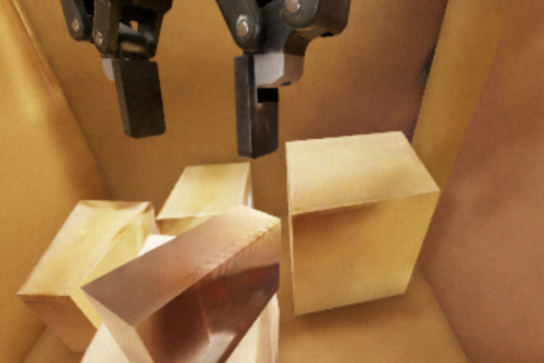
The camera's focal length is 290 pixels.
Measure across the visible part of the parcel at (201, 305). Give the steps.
Actual size ≈ 12.5 cm
Endpoints: (126, 356), (279, 254)
Size in the image = √((279 − 126)² + (356 − 254)²) = 184 px
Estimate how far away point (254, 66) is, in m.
0.102
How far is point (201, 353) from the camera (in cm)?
18.5
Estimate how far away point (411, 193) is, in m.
0.315
